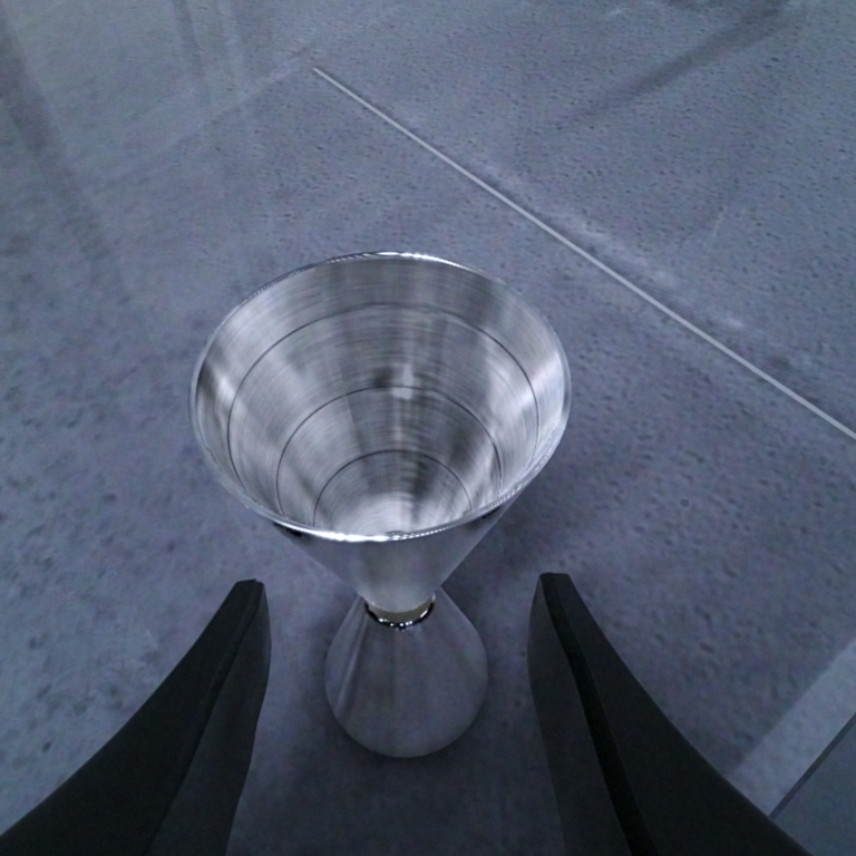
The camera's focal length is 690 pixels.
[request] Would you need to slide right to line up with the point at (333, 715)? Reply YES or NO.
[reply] NO
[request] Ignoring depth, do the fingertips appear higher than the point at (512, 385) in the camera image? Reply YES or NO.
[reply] NO.
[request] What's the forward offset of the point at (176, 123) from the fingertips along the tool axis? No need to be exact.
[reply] About 27 centimeters.
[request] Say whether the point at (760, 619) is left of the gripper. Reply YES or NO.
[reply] NO
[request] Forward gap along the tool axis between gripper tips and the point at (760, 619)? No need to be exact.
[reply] Estimated 3 centimeters.
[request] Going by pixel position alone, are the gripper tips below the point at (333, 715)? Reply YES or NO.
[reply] NO.
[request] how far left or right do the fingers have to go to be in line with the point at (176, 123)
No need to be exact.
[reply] 12 centimeters to the left.
